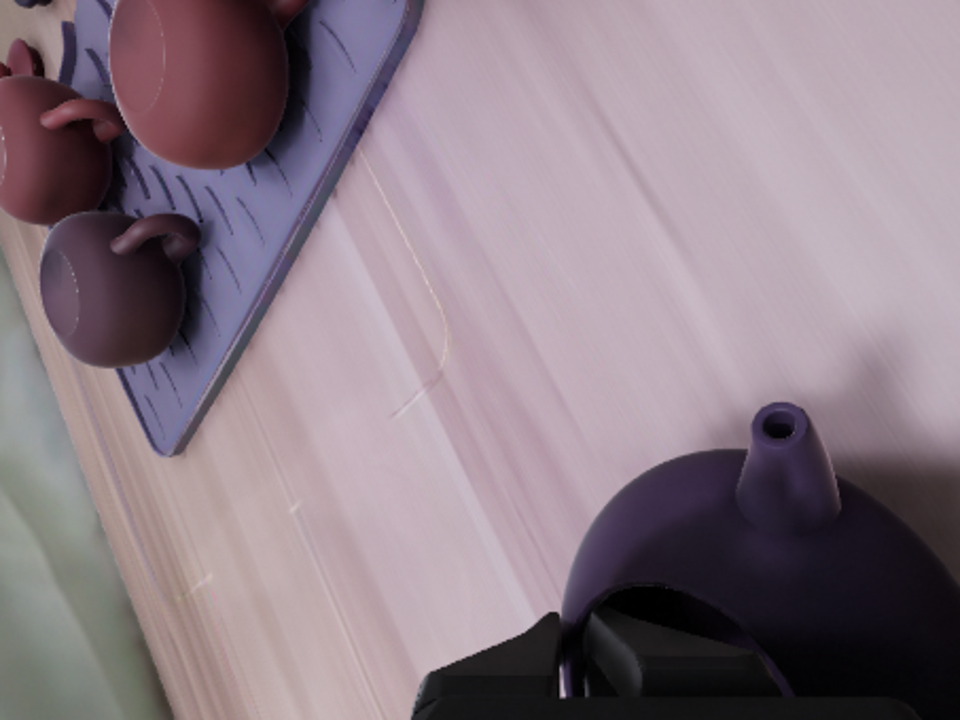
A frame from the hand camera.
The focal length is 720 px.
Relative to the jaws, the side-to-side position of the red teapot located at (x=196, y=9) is 5.2 in to the left.
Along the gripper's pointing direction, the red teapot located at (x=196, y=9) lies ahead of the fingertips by 4.7 in.
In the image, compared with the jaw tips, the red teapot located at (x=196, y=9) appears higher.
